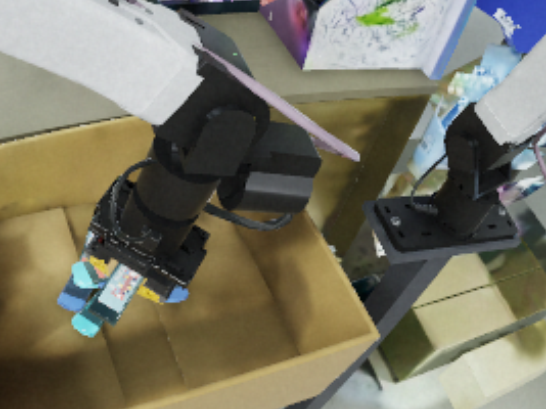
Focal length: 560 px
**From the camera's point of view, which is nearer: the black pen tray near 248,1 or the spot at pixel 152,285?
Options: the black pen tray near 248,1 | the spot at pixel 152,285**
the spot at pixel 152,285

**Compute the norm of the vector from the spot at pixel 262,332 to the black pen tray near 248,1.
Options: 24.2 cm | 53.2 cm**
53.2 cm

**Please report the distance between the lens and the spot at pixel 317,187.
Options: 44.8 cm | 96.1 cm**
96.1 cm

**From this vantage point, how far off is the spot at pixel 471,336?
Options: 256.3 cm | 137.1 cm**
137.1 cm

**What distance is the spot at pixel 283,199 from the camera at?
Options: 71.4 cm | 43.1 cm**
43.1 cm

**Is the spot at pixel 262,332 nearer to the point the photo was taken from than the spot at pixel 197,240?
Options: Yes | No**
No

